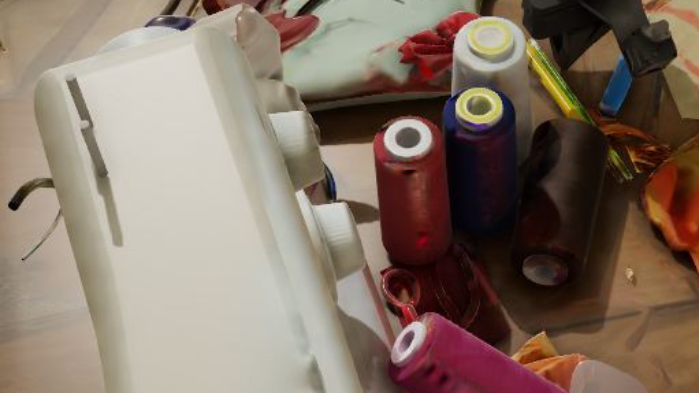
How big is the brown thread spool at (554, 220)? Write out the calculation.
Real size ≈ 11.5 cm
Edge pixels: (542, 284), (575, 119)
Size in pixels = sqrt((575 - 542)^2 + (284 - 119)^2) = 168 px
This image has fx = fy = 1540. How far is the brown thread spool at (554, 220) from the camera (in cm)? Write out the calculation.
Distance = focal length * real size / size in pixels = 1540 * 11.5 / 168 = 105.4 cm
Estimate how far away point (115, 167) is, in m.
0.745
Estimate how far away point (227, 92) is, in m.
0.771
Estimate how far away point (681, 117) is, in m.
1.098
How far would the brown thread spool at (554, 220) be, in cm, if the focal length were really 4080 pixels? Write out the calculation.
Distance = focal length * real size / size in pixels = 4080 * 11.5 / 168 = 279.3 cm
